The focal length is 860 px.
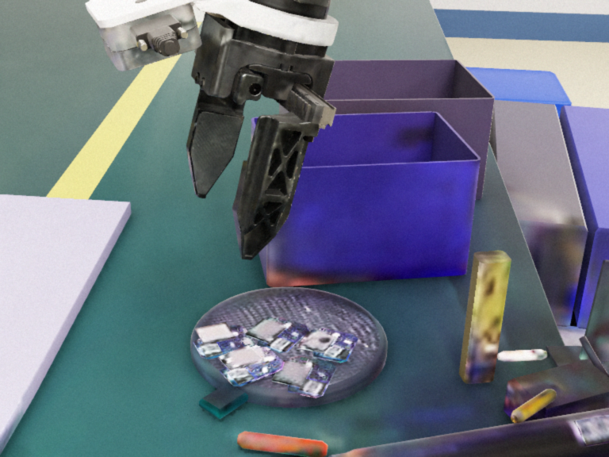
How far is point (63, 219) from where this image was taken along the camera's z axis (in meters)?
0.676

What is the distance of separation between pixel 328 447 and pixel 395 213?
19.4 cm

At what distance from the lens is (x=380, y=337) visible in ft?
1.776

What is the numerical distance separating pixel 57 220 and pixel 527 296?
36.0 cm

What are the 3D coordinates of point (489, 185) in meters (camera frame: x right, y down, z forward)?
(0.168, -0.039, 0.785)

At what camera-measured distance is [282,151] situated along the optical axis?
408 mm

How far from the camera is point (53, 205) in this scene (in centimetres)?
69.8

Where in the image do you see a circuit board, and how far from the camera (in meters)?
(232, 339), 0.533 meters

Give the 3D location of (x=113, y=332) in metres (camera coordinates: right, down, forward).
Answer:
(-0.123, 0.067, 0.556)

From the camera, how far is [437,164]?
58.8 cm

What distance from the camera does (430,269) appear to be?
24.61 inches

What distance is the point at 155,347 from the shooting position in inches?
21.33

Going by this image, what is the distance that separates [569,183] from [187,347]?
49.1cm

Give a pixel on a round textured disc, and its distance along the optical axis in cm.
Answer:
(266,301), 57.5 cm

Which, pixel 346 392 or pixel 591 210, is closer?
pixel 346 392

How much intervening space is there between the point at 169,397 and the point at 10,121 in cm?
51.4

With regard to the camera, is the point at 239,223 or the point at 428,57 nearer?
the point at 239,223

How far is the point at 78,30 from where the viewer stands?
126.1 cm

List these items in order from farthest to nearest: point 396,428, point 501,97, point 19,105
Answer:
point 501,97
point 19,105
point 396,428
